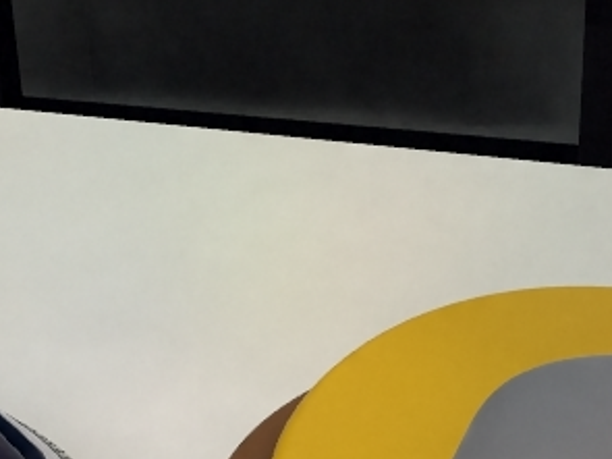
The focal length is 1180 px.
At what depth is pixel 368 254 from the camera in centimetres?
27.7

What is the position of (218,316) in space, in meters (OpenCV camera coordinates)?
(-0.018, 0.018, 0.248)

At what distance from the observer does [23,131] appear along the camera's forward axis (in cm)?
38.1

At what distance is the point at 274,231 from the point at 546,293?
159 mm

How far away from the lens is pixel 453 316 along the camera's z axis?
5.23 inches

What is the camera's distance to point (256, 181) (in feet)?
1.076

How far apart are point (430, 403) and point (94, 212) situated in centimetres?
20.6

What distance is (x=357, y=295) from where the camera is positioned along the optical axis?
0.837 feet

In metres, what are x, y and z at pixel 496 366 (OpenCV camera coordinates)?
(0.020, 0.014, 0.122)

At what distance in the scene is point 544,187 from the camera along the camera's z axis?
316 mm

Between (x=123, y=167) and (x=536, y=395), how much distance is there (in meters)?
0.291

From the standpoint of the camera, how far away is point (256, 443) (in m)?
0.120

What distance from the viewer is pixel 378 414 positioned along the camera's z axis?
0.114 m

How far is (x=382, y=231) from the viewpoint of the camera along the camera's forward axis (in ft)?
0.951

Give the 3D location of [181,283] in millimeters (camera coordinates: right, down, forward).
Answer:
(-28, 12, 264)
